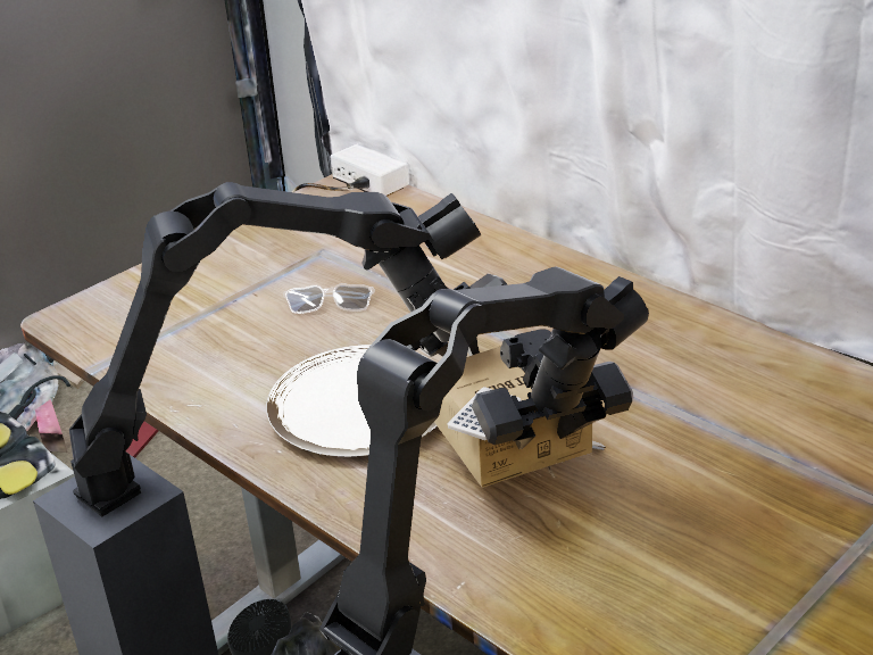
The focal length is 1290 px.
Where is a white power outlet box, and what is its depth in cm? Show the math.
Location: (387, 176)
Endpoints: (331, 156), (406, 185)
Span in the image = sqrt((406 - 331)^2 + (185 - 156)^2) = 80 px
True span: about 15.5 cm
Distance from the camera = focal length * true span / span in the image = 1290 * 15.5 / 80 = 249.9 cm
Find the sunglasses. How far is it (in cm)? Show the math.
Location: (294, 299)
Endpoints: (286, 299), (370, 296)
Span in the image = sqrt((370 - 286)^2 + (299 - 296)^2) = 84 px
True span: about 13.2 cm
Distance from the camera = focal length * true span / span in the image = 1290 * 13.2 / 84 = 202.7 cm
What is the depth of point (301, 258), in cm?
218.4
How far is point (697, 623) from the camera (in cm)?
144.1
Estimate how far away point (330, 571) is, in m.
2.79
